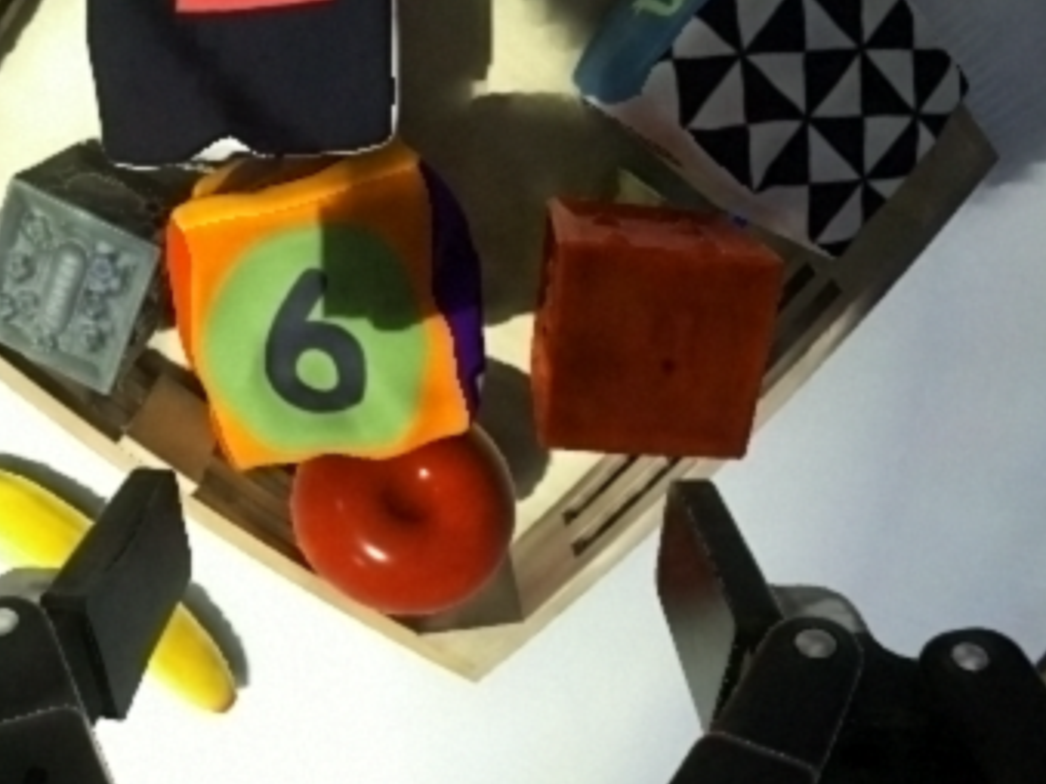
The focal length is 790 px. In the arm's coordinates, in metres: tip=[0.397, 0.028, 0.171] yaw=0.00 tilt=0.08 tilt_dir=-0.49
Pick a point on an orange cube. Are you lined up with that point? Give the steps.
Orange cube: at (390, 282)
Going straight down, the gripper lands at: (415, 327)
Offset right in the image ≈ -0.006 m
Offset up in the image ≈ 0.013 m
Image right, in the arm's axes = (cos(yaw), sin(yaw)) = (cos(0.00), sin(0.00)) = (1.000, 0.000)
Image up, in the arm's axes = (-sin(yaw), cos(yaw)) = (0.000, 1.000)
Move = offset right × image right + offset up × image up = -0.006 × (1.000, 0.000) + 0.013 × (0.000, 1.000) = (-0.006, 0.013) m
New position = tip + move = (0.397, 0.028) + (-0.006, 0.013) = (0.391, 0.041) m
Distance to move = √((-0.006)² + 0.013²) = 0.014 m
Lined up (within 0.02 m)? 0.014 < 0.02, so yes
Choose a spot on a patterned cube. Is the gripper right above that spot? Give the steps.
Patterned cube: at (720, 72)
Going straight down, the gripper lands at: (415, 327)
Offset right in the image ≈ 0.077 m
Offset up in the image ≈ 0.067 m
Image right, in the arm's axes = (cos(yaw), sin(yaw)) = (cos(0.00), sin(0.00)) = (1.000, 0.000)
Image up, in the arm's axes = (-sin(yaw), cos(yaw)) = (0.000, 1.000)
Move = offset right × image right + offset up × image up = 0.077 × (1.000, 0.000) + 0.067 × (0.000, 1.000) = (0.077, 0.067) m
New position = tip + move = (0.397, 0.028) + (0.077, 0.067) = (0.474, 0.095) m
Distance to move = √(0.077² + 0.067²) = 0.102 m
Lined up (within 0.02 m)? 0.102 ≥ 0.02, so no
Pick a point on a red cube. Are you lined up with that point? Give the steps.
Red cube: at (680, 328)
Going straight down, the gripper lands at: (415, 327)
Offset right in the image ≈ 0.061 m
Offset up in the image ≈ 0.009 m
Image right, in the arm's axes = (cos(yaw), sin(yaw)) = (cos(0.00), sin(0.00)) = (1.000, 0.000)
Image up, in the arm's axes = (-sin(yaw), cos(yaw)) = (0.000, 1.000)
Move = offset right × image right + offset up × image up = 0.061 × (1.000, 0.000) + 0.009 × (0.000, 1.000) = (0.061, 0.009) m
New position = tip + move = (0.397, 0.028) + (0.061, 0.009) = (0.458, 0.037) m
Distance to move = √(0.061² + 0.009²) = 0.062 m
Lined up (within 0.02 m)? 0.062 ≥ 0.02, so no
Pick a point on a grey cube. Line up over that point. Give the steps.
Grey cube: at (103, 266)
Going straight down, the gripper lands at: (415, 327)
Offset right in the image ≈ -0.094 m
Offset up in the image ≈ 0.012 m
Image right, in the arm's axes = (cos(yaw), sin(yaw)) = (cos(0.00), sin(0.00)) = (1.000, 0.000)
Image up, in the arm's axes = (-sin(yaw), cos(yaw)) = (0.000, 1.000)
Move = offset right × image right + offset up × image up = -0.094 × (1.000, 0.000) + 0.012 × (0.000, 1.000) = (-0.094, 0.012) m
New position = tip + move = (0.397, 0.028) + (-0.094, 0.012) = (0.303, 0.040) m
Distance to move = √((-0.094)² + 0.012²) = 0.095 m
Lined up before moving (within 0.02 m)? 0.095 ≥ 0.02, so no
